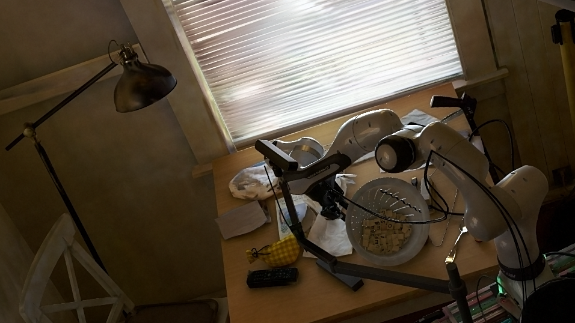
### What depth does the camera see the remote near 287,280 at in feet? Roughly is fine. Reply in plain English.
The camera is 11 ft from the remote near 287,280.

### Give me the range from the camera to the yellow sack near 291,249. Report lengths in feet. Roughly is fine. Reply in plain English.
12 ft, roughly.

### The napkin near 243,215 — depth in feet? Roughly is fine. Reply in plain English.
About 12 ft.

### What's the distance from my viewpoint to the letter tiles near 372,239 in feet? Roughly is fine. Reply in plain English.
About 11 ft from the camera.

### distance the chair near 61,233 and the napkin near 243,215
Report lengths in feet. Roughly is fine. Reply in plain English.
2 ft or so.

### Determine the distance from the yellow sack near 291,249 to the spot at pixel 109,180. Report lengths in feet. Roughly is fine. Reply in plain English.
approx 3 ft

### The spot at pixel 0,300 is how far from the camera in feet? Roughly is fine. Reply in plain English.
The depth is 13 ft.

